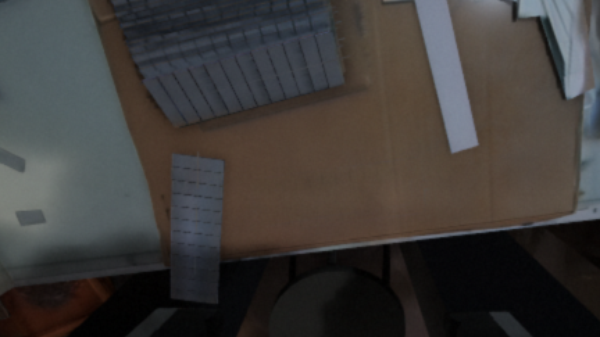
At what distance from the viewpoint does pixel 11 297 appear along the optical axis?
42.30 inches

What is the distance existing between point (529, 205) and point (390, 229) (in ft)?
0.365

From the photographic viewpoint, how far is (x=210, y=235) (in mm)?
300

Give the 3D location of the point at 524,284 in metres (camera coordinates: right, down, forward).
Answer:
(0.265, 0.138, 0.391)

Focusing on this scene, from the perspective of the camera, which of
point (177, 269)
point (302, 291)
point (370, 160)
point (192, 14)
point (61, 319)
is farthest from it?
point (61, 319)

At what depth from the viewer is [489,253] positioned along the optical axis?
472 mm

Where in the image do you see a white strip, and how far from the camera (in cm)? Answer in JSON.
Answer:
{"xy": [432, 21], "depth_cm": 24.0}

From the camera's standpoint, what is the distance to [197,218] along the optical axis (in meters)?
0.297

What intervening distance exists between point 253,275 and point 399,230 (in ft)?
1.760

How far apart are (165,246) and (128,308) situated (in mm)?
269

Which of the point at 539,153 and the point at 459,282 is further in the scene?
the point at 459,282

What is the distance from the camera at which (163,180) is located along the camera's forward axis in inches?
11.63

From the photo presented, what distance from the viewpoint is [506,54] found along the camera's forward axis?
240mm

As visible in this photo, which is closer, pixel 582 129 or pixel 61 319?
pixel 582 129

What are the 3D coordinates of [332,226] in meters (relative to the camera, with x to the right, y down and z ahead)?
(0.028, 0.047, 0.287)

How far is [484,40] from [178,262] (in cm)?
29.1

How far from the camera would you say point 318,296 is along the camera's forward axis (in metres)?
0.694

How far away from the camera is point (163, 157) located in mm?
291
